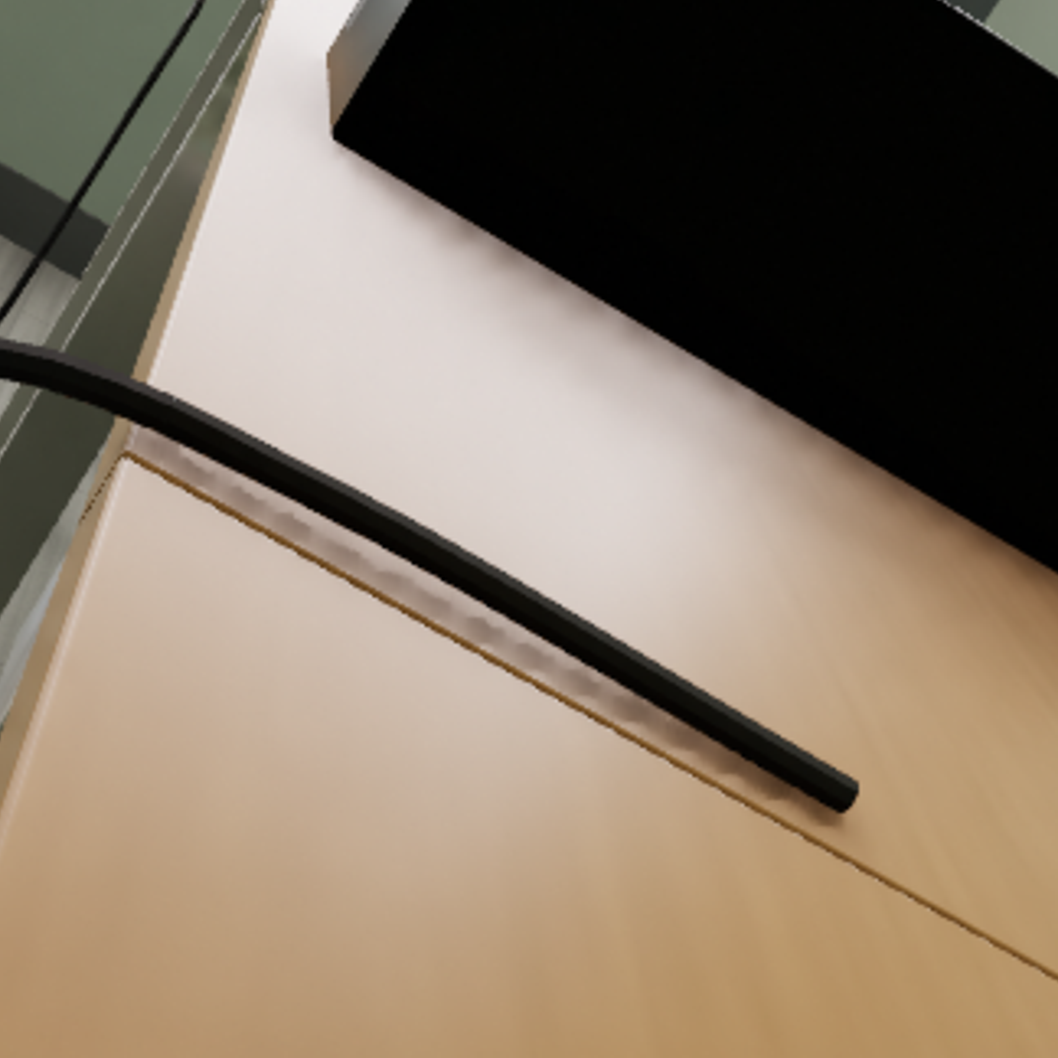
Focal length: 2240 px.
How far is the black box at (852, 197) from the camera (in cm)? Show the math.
True span ≈ 13.9 cm
Edges: (740, 385), (963, 13)
Span in the image = √((963 − 740)² + (385 − 13)²) = 434 px
Depth = focal length × true span ÷ span in the image = 2240 × 13.9 ÷ 434 = 71.7 cm
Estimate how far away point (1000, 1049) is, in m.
0.346
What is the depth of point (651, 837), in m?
0.340
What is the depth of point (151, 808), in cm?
25.8
